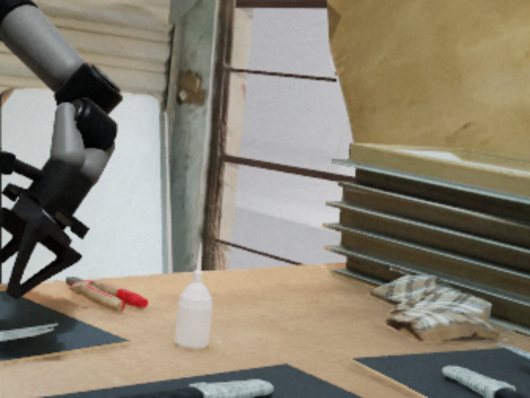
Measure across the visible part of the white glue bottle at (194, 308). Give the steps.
True span ≈ 7.0 cm
Opposite edges: (191, 347), (197, 284)
Span in the image = √((197 − 191)² + (347 − 284)²) = 63 px
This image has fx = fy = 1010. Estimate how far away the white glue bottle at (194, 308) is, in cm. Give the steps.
Distance = focal length × true span ÷ span in the image = 1010 × 7.0 ÷ 63 = 112.2 cm
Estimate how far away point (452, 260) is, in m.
1.463
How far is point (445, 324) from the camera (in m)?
1.300
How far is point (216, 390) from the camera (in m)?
0.951
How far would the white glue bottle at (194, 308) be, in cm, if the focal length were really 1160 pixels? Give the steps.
Distance = focal length × true span ÷ span in the image = 1160 × 7.0 ÷ 63 = 128.9 cm
